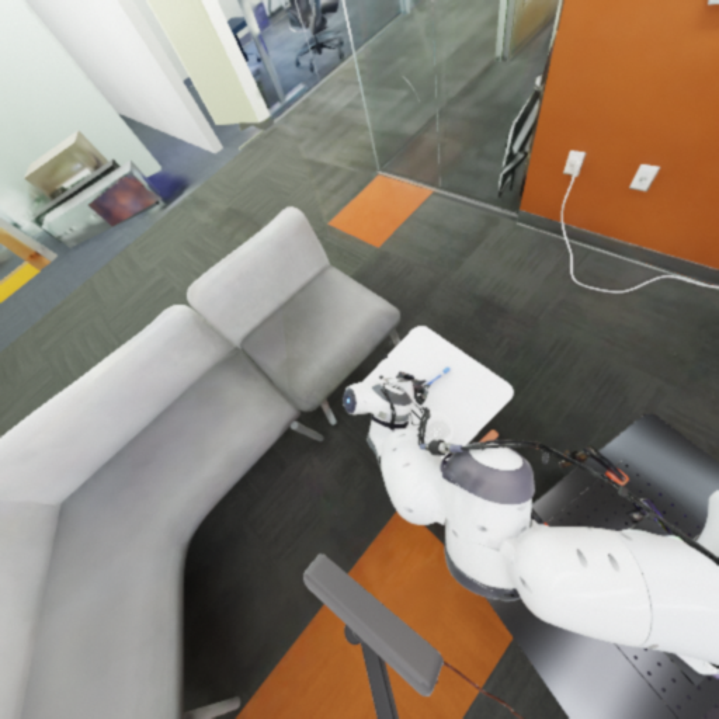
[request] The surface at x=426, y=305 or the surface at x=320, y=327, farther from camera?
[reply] The surface at x=426, y=305
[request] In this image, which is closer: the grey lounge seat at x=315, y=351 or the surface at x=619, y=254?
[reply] The grey lounge seat at x=315, y=351
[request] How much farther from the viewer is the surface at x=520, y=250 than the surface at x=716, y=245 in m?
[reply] 0.53 m
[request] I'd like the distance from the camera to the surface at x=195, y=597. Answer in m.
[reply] 1.55 m
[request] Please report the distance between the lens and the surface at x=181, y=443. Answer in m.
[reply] 1.47 m
